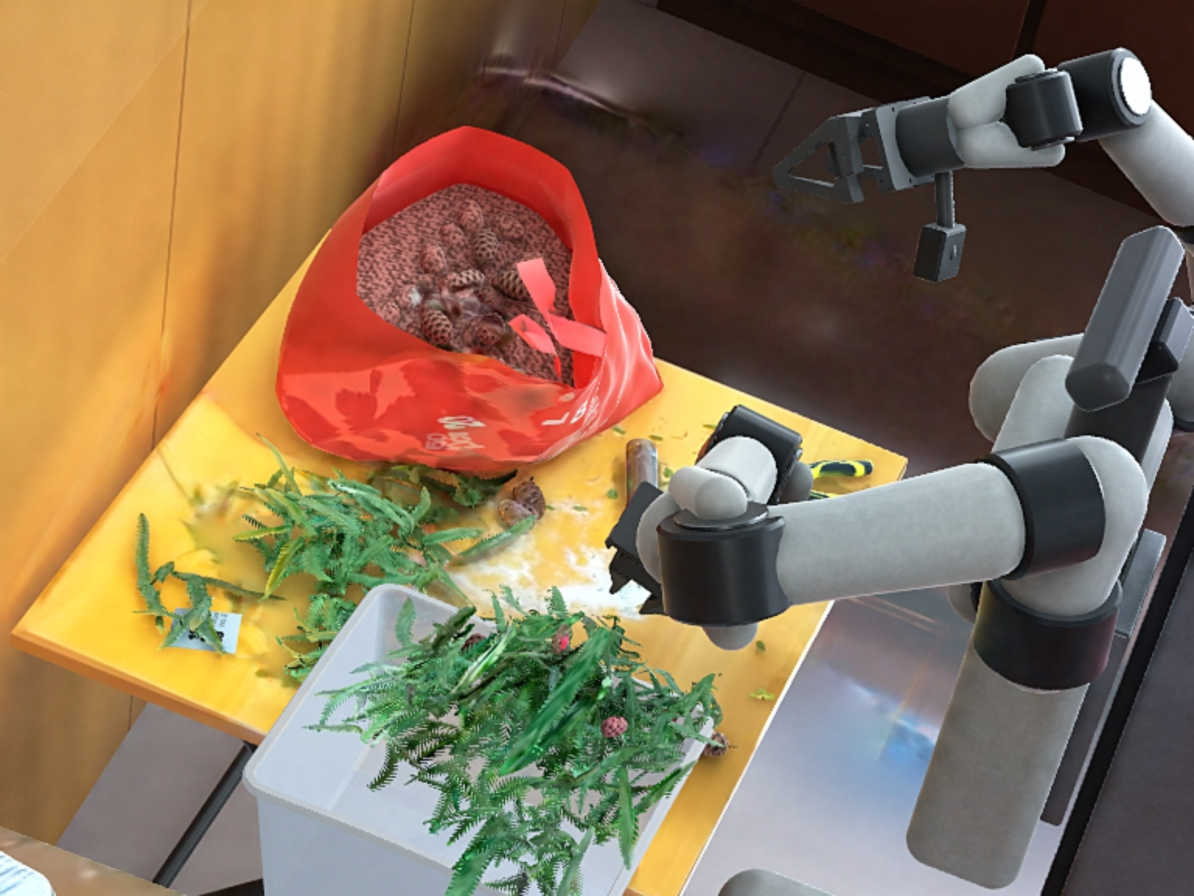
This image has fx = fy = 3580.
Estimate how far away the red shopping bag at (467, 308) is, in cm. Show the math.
True span ≈ 31.2 cm
Edges: (278, 399), (595, 248)
Span in pixels = √((595 − 278)² + (399 − 248)²) = 351 px
Distance from the camera = focal length × true span ÷ span in pixels = 3580 × 31.2 ÷ 351 = 318.2 cm
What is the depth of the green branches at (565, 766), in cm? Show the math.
True span ≈ 23.8 cm
Edges: (446, 620), (633, 850)
Span in pixels = √((633 − 446)² + (850 − 620)²) = 296 px
Distance from the camera = focal length × true span ÷ span in pixels = 3580 × 23.8 ÷ 296 = 287.9 cm
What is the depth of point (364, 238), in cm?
324.6
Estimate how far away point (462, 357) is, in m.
3.037
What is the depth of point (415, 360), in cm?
307.6
